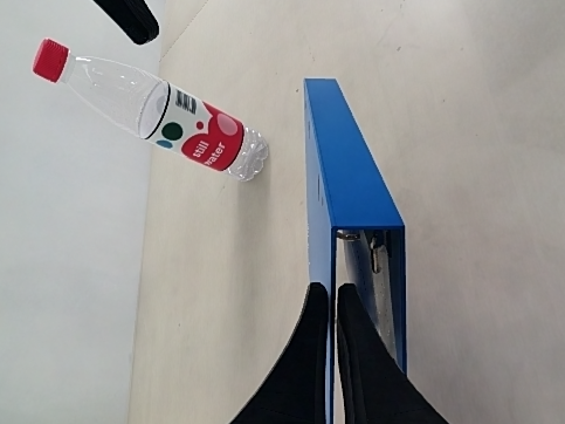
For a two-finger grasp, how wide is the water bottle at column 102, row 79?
about 6.1 cm
